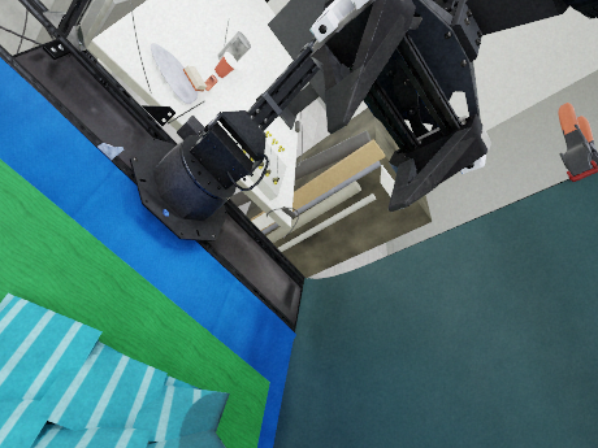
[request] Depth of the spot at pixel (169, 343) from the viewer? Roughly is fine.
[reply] 40 cm
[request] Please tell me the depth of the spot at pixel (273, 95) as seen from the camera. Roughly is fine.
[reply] 64 cm
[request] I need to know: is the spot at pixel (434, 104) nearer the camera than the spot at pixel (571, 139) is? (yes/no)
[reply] yes
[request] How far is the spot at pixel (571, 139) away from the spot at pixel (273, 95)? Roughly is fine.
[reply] 53 cm
